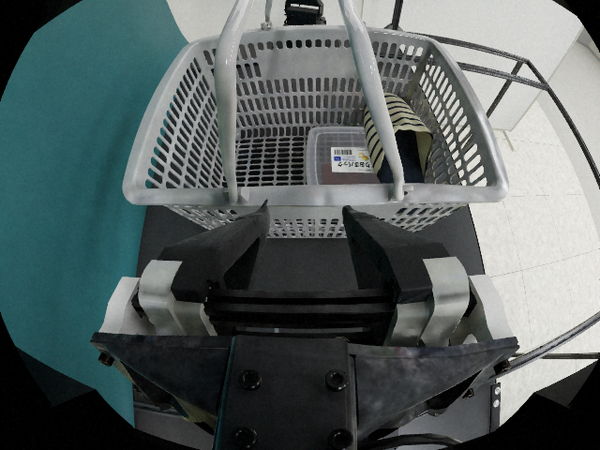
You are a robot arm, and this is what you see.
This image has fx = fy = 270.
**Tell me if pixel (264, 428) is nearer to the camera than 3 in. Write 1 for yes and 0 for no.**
1

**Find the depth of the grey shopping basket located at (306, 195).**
That's 9.6 in.

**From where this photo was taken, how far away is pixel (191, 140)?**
Maybe 15.9 in.

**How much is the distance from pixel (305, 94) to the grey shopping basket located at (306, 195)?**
That's roughly 13.0 in.

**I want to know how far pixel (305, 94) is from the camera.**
Close to 19.0 in.

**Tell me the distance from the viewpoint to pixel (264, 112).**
Around 20.6 in.

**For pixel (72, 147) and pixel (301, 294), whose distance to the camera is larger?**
That's pixel (72, 147).

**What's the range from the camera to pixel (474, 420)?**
That's 13.3 in.

